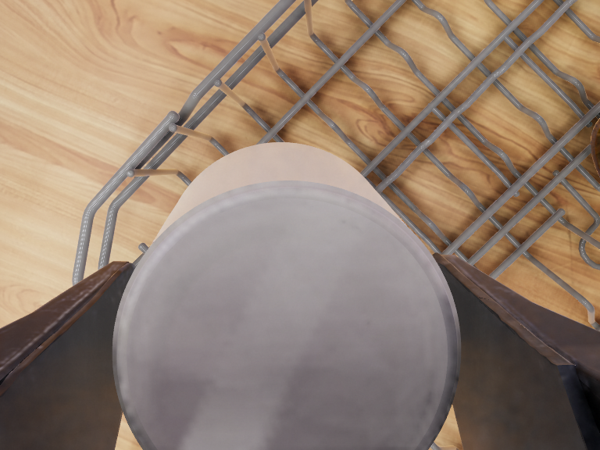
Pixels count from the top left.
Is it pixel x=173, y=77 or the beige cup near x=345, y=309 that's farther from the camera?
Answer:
Pixel x=173, y=77.
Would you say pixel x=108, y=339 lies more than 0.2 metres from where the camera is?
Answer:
Nope.
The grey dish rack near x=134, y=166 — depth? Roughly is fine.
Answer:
0.29 metres.
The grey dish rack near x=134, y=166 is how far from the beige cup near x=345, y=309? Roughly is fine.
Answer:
0.21 metres.
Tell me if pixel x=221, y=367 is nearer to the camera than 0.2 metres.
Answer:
Yep.
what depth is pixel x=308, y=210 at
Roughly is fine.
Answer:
0.10 metres.
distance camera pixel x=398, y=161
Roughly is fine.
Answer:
0.38 metres.
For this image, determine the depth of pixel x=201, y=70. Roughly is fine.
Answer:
0.38 metres.
